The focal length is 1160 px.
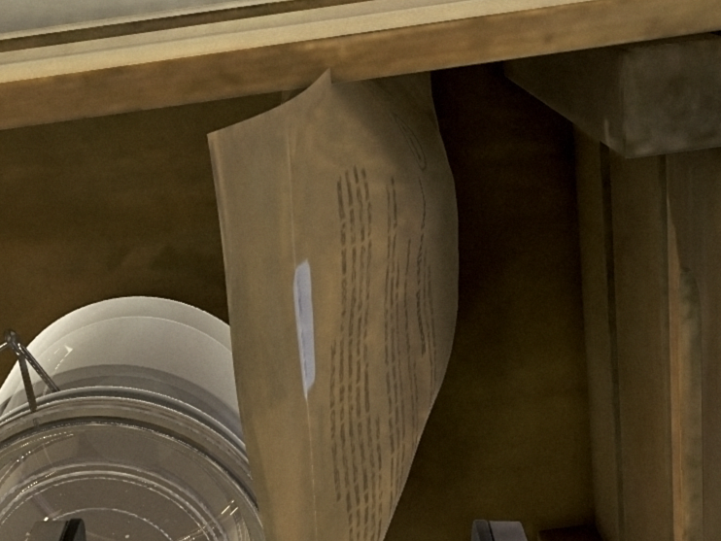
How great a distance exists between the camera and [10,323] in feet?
1.204

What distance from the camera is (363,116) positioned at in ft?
0.774

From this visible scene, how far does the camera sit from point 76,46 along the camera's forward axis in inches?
11.61

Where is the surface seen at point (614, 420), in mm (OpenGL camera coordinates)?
(77, -45, -355)

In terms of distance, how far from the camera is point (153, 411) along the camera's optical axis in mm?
279

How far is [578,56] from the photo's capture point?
26.0cm

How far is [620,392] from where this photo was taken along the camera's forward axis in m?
0.346

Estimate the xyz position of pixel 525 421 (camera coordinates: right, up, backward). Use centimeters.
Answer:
(5.5, -5.0, -38.9)

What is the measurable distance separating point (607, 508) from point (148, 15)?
211 mm

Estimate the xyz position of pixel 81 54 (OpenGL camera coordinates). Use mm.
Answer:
(-62, 48, -256)

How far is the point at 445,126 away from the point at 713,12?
143 mm

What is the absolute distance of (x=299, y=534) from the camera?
0.197 m

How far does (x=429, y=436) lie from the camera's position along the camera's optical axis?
1.272 feet

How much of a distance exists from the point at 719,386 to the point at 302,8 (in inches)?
5.78

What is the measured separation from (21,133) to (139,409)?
11.6cm

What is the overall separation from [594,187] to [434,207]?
0.075 m

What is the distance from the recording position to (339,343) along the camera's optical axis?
223 millimetres
